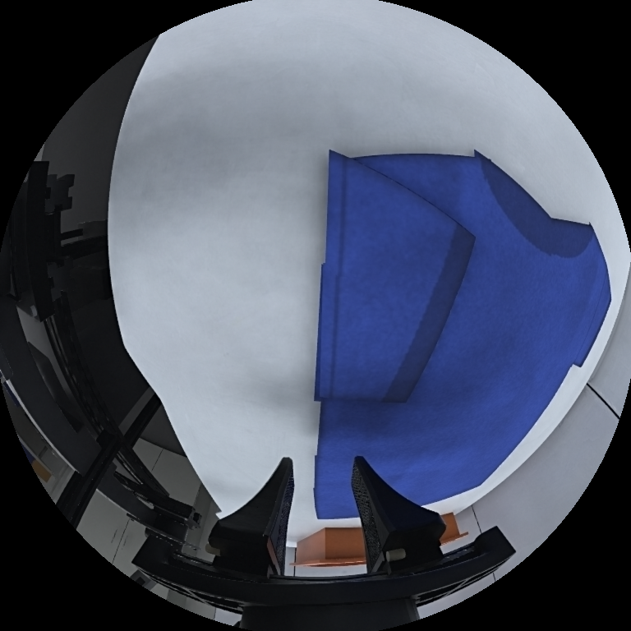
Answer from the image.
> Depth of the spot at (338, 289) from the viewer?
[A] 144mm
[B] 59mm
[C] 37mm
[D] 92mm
[D] 92mm
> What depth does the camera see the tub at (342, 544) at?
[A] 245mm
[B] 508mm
[A] 245mm
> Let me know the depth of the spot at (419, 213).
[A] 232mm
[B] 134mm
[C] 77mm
[C] 77mm
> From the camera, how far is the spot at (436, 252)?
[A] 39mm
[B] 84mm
[B] 84mm
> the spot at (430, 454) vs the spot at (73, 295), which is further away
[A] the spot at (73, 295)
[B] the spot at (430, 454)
[A] the spot at (73, 295)
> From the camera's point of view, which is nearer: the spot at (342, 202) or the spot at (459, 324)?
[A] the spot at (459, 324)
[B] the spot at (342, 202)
[B] the spot at (342, 202)
